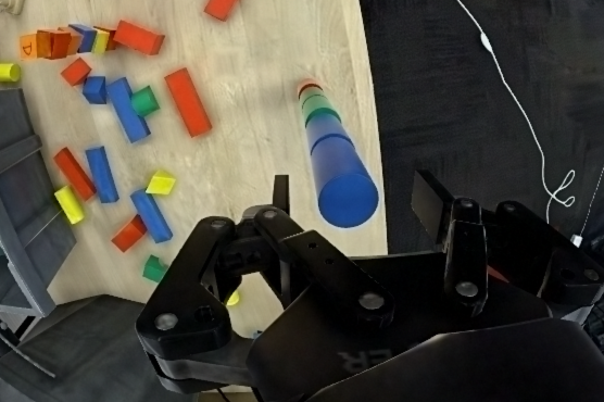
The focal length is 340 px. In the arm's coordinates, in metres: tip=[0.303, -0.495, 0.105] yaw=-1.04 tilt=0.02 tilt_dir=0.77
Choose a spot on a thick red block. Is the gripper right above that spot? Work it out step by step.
Thick red block: at (131, 29)
Where the gripper would land: (340, 158)
Gap right in the picture ≈ -0.230 m
Gap up in the picture ≈ 0.110 m
Picture right, in the arm's axes = (cos(yaw), sin(yaw)) = (cos(-1.04), sin(-1.04)) = (0.506, -0.862)
Picture up, in the arm's axes = (-sin(yaw), cos(yaw)) = (0.862, 0.506)
Move = gap right × picture right + gap up × picture up = -0.230 × (0.506, -0.862) + 0.110 × (0.862, 0.506) = (-0.022, 0.254) m
Goal = tip + move = (0.303, -0.495) + (-0.022, 0.254) = (0.281, -0.241) m
Distance to move = √((-0.022)² + 0.254²) = 0.255 m
Lined up (within 0.02 m)? 0.255 ≥ 0.02, so no
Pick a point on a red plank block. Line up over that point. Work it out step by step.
Red plank block: at (181, 80)
Where the gripper would land: (340, 158)
Gap right in the picture ≈ -0.171 m
Gap up in the picture ≈ 0.034 m
Picture right, in the arm's axes = (cos(yaw), sin(yaw)) = (cos(-1.04), sin(-1.04)) = (0.506, -0.862)
Picture up, in the arm's axes = (-sin(yaw), cos(yaw)) = (0.862, 0.506)
Move = gap right × picture right + gap up × picture up = -0.171 × (0.506, -0.862) + 0.034 × (0.862, 0.506) = (-0.057, 0.165) m
Goal = tip + move = (0.303, -0.495) + (-0.057, 0.165) = (0.246, -0.330) m
Distance to move = √((-0.057)² + 0.165²) = 0.175 m
Lined up before moving (within 0.02 m)? 0.175 ≥ 0.02, so no
